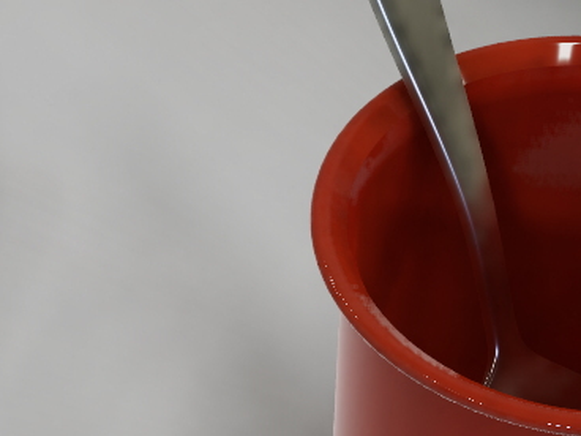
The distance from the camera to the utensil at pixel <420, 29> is 709 mm.
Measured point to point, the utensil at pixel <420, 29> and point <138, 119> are 129 mm apart.
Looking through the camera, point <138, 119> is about 827 mm away.
